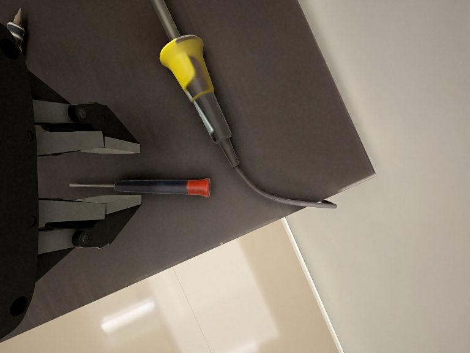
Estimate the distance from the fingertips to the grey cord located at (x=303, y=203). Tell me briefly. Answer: I estimate 0.147 m.
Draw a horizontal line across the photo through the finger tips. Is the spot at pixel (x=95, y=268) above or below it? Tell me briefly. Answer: In the photo, the spot at pixel (x=95, y=268) is below the finger tips.
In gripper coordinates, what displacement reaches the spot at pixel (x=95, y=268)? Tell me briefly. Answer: Shift 0.049 m left, 0.083 m down and 0.040 m forward.
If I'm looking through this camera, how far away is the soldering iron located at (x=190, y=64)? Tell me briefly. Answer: Estimated at 0.172 m.
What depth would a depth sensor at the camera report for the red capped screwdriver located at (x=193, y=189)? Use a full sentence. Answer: The red capped screwdriver located at (x=193, y=189) sits about 0.189 m away.
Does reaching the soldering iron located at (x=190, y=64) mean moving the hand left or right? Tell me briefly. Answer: My answer: right.
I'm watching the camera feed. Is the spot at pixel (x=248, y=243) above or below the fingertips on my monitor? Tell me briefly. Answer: In the image, the spot at pixel (x=248, y=243) is below the fingertips.
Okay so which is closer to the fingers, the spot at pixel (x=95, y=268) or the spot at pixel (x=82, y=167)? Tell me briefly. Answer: That would be the spot at pixel (x=82, y=167).
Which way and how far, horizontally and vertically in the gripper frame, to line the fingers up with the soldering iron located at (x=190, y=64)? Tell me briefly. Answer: The gripper should go 0.042 m right and 0.082 m up.
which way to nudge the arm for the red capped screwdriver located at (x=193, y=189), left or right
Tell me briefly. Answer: Looks like right.
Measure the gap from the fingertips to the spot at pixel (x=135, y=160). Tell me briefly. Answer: My estimate: 0.049 m.
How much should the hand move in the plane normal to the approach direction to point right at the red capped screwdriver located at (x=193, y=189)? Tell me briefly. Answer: Move the gripper 0.039 m right and 0.013 m down.
